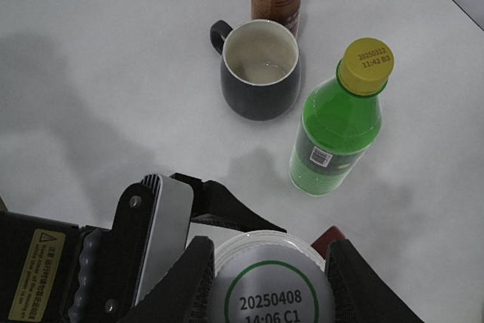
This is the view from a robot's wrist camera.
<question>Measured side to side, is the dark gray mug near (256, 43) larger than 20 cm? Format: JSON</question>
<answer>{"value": false}</answer>
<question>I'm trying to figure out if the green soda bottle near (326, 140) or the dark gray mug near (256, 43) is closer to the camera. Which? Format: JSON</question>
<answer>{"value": "green soda bottle"}</answer>
